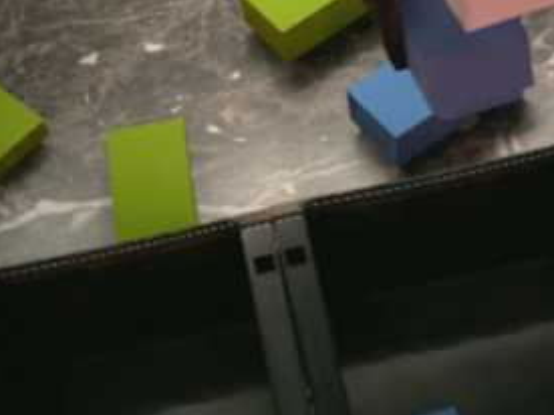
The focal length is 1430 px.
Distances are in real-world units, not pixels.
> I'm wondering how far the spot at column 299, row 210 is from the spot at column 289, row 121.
5.0 in
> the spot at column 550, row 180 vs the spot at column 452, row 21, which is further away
the spot at column 550, row 180
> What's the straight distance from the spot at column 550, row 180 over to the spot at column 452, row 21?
4.0 in
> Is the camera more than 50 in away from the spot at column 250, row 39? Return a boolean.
false
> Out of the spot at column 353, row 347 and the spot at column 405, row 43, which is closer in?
the spot at column 405, row 43
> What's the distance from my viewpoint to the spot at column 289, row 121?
22.9 in
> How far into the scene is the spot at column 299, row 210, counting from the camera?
18.2 in
